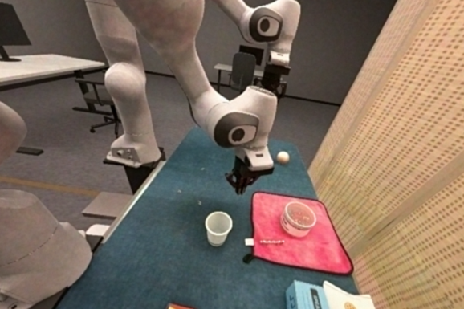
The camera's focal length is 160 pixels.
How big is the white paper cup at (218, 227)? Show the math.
Actual size ≈ 10.0 cm
Edge pixels: (218, 211), (218, 245)
Apparent size = 245 - 211 = 34 px
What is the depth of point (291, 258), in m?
0.511
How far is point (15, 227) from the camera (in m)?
0.269
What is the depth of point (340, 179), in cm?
124.9
